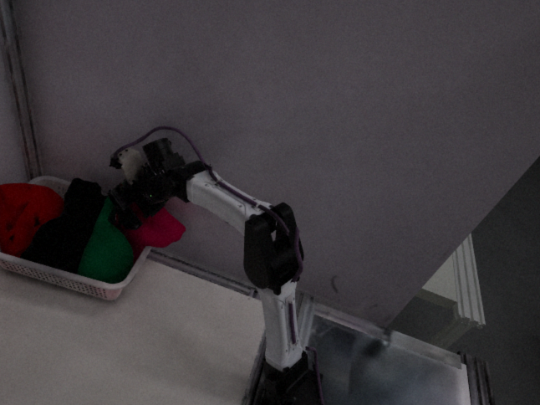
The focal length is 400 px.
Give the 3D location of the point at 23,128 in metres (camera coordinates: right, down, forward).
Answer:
(-0.583, -0.175, 0.982)

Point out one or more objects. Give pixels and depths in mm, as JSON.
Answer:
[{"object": "white laundry basket", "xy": [51, 274], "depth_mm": 874}]

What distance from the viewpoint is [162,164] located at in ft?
2.703

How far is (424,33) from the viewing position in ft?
2.138

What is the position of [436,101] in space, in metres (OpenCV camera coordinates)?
(0.298, -0.179, 0.714)

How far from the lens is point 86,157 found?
3.351 ft

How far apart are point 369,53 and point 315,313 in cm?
68.3

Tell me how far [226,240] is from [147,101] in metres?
0.407

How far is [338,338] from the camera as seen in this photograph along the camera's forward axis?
3.441ft

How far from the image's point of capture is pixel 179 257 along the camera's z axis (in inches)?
45.87

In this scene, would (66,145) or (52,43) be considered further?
(66,145)

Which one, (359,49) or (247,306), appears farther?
(247,306)

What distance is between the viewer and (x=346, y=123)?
30.90 inches

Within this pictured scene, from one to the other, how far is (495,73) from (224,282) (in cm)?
82.3

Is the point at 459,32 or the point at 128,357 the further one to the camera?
the point at 128,357

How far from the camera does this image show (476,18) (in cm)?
62.0

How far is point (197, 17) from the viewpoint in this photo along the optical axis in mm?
731

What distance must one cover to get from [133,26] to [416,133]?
0.571 m
